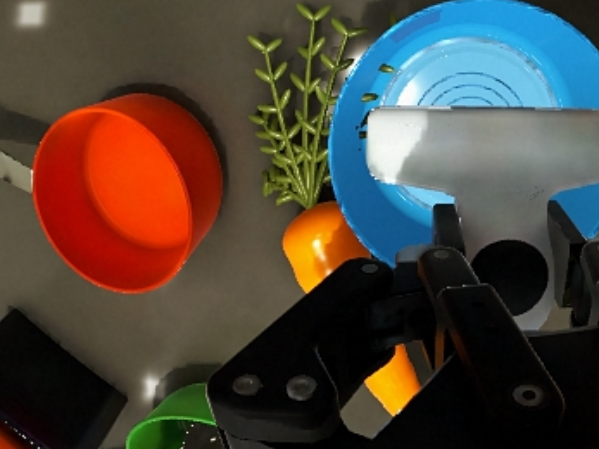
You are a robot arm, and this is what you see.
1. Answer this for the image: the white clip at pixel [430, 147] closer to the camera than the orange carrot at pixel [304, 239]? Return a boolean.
true
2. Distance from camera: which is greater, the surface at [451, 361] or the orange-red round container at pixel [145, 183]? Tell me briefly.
The orange-red round container at pixel [145, 183] is further.
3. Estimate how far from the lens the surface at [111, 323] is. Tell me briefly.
Roughly 30.2 cm from the viewpoint.
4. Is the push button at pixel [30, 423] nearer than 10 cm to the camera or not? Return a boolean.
false
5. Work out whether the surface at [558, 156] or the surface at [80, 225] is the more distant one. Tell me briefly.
I think the surface at [80, 225].
